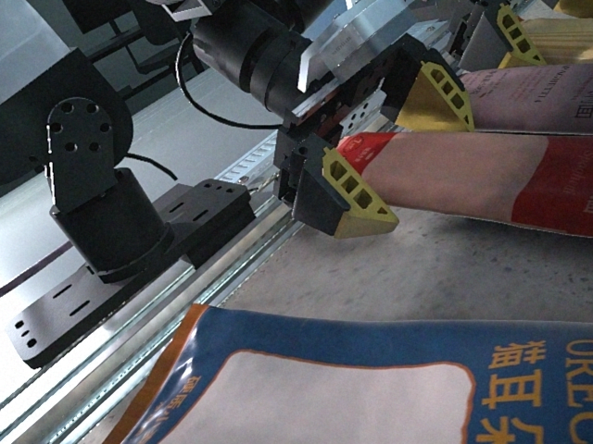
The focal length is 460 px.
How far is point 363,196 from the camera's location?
282 mm

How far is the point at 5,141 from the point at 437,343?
1.92m

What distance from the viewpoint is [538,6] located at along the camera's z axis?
52.9 cm

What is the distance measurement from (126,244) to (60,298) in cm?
7.0

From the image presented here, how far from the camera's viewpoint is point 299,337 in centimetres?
21.4

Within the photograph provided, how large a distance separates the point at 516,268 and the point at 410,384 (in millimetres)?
108

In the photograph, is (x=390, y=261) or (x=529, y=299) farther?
(x=390, y=261)

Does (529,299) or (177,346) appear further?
(177,346)

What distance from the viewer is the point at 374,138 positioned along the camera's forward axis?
0.35 m

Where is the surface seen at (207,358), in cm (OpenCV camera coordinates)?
(-4.3, 6.5, 21.8)

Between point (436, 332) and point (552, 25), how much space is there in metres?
0.37

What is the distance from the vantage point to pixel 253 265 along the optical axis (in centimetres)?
36.8

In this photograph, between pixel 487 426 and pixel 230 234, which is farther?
pixel 230 234

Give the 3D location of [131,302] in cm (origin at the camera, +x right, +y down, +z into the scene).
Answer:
(-12.7, 6.2, 35.2)

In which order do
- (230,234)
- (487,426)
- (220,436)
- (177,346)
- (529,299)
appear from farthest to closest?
(230,234) → (177,346) → (529,299) → (220,436) → (487,426)

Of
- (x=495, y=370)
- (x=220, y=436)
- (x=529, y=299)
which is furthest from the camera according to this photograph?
(x=529, y=299)

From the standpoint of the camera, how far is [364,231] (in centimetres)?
28.8

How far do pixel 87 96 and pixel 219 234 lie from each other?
0.14 meters

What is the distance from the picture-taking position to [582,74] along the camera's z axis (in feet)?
1.02

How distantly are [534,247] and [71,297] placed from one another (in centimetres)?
30.5

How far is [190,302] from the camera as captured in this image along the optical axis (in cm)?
35.4

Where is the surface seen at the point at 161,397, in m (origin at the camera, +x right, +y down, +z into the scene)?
(-0.063, 0.082, 0.213)

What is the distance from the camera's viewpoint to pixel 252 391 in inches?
7.41
